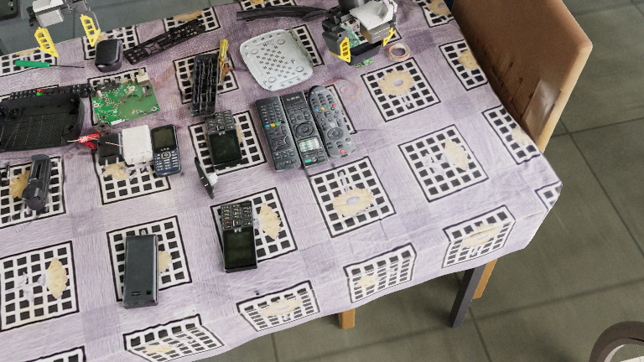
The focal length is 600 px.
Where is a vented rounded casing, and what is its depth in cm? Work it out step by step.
Pixel: (272, 55)
Endpoints: (250, 72), (304, 46)
Size in pixels = √((304 − 250)² + (72 − 46)²) = 60 px
Physical size ≈ 12.7 cm
Distance = focal length × physical size ÷ size in pixels = 600 × 12.7 ÷ 60 = 127.0 cm
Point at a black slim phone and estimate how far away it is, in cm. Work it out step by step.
Pixel: (144, 255)
Endpoints: (124, 271), (158, 271)
Size in pixels = 158 − 124 = 34 px
Physical size ≈ 5.6 cm
Distance = focal length × physical size ÷ size in pixels = 600 × 5.6 ÷ 34 = 98.8 cm
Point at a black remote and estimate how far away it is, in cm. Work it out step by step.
Pixel: (275, 125)
Endpoints: (265, 137), (289, 129)
Size in pixels = √((289 − 265)² + (137 − 129)²) = 25 px
Physical size ≈ 4.9 cm
Distance = focal length × physical size ÷ size in pixels = 600 × 4.9 ÷ 25 = 117.6 cm
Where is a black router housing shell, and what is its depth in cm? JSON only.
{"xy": [26, 125], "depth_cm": 120.7}
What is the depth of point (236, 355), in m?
1.66
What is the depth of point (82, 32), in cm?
245.2
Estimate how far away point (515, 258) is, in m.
1.80
